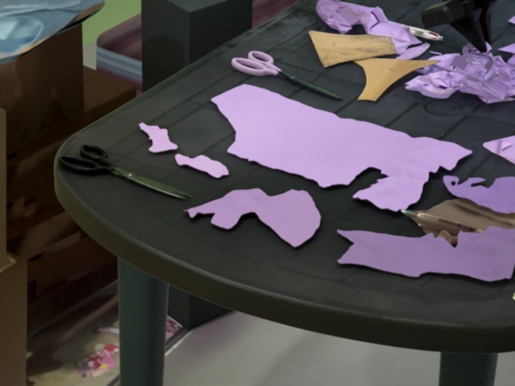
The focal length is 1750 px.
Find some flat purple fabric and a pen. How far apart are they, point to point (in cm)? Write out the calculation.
Flat purple fabric: at (471, 261), depth ≈ 226.3 cm
Pen: at (459, 225), depth ≈ 233.9 cm
Offset across the image ≈ 4.5 cm
Depth offset = 233.9 − 226.3 = 7.6 cm
Total distance = √(offset across the image² + depth offset²) = √(4.5² + 7.6²) = 8.8 cm
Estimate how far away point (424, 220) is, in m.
2.36
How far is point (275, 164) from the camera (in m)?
2.50
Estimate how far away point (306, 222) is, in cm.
233.9
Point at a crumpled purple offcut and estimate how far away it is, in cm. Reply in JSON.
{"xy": [378, 24], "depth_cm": 293.7}
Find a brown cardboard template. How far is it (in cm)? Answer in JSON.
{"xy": [338, 51], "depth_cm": 286.9}
